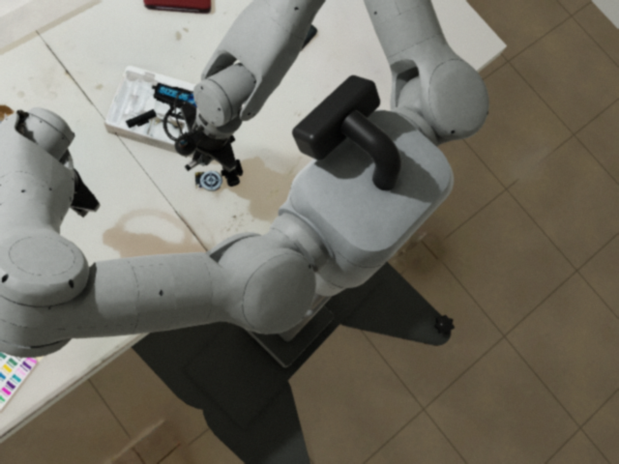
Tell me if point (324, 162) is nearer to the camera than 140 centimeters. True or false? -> True
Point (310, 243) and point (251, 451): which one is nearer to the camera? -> Point (310, 243)
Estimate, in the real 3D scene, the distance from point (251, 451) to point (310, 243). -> ~124.6 centimeters
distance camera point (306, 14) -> ~94.5 centimeters
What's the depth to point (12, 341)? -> ~65.4 centimeters
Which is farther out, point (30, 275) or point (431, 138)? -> Point (431, 138)
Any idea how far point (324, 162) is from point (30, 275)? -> ~38.6 centimeters
